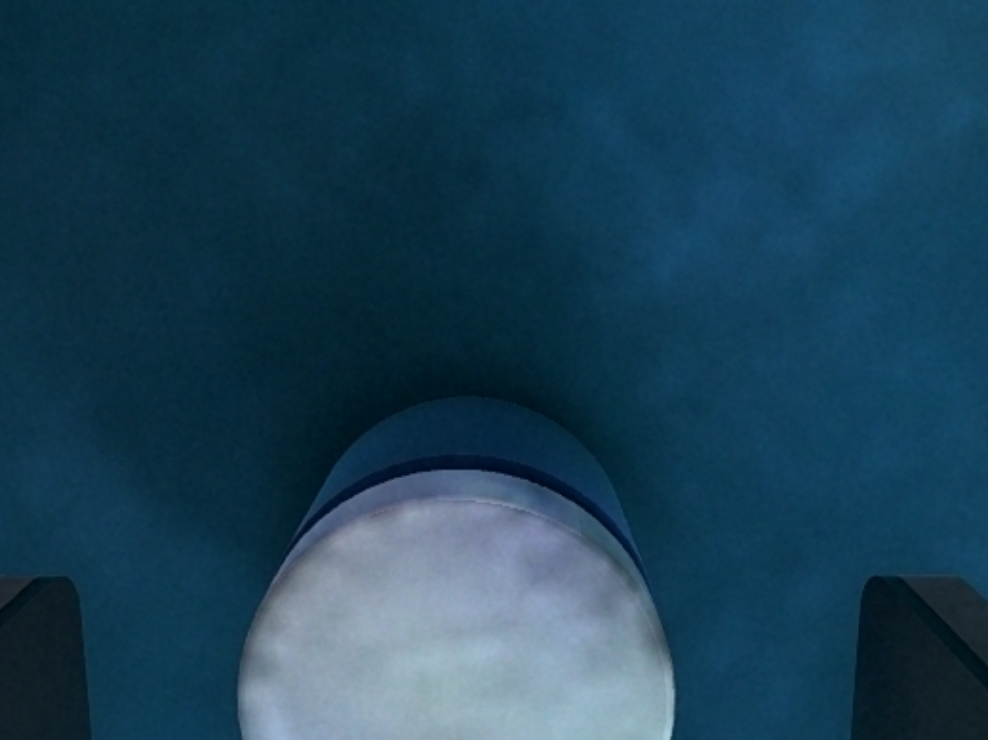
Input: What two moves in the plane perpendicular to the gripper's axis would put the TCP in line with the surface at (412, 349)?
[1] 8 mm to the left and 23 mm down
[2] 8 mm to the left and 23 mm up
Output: [2]
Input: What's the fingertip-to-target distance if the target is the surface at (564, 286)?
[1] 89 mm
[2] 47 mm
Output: [2]
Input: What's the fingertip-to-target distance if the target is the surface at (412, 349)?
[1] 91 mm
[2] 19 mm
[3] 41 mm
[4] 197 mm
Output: [3]
